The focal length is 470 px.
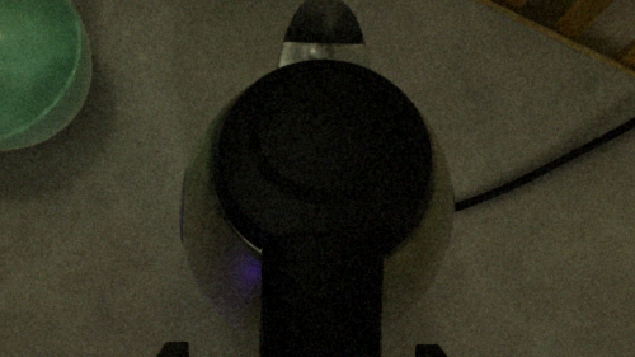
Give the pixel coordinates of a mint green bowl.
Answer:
(0, 83)

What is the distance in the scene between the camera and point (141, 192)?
0.39 metres

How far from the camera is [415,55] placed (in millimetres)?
433

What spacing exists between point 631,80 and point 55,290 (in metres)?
0.52

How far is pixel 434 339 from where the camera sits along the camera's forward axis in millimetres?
369

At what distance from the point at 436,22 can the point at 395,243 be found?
0.33 metres

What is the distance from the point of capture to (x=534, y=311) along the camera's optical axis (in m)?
0.38

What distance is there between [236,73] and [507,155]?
24.5cm

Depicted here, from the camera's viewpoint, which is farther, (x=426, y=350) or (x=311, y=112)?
(x=311, y=112)

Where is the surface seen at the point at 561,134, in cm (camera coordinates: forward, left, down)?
(42.0, -20.9, -3.7)

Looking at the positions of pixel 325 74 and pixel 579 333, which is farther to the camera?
pixel 579 333

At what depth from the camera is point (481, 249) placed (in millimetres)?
390

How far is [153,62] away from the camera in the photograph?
0.42m

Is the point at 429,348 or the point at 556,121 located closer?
the point at 429,348

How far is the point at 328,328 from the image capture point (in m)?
0.15

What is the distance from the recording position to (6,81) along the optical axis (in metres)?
0.40

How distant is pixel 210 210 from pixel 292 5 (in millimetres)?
314

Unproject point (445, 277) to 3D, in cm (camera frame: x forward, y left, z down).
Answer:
(38.2, -10.3, 8.1)
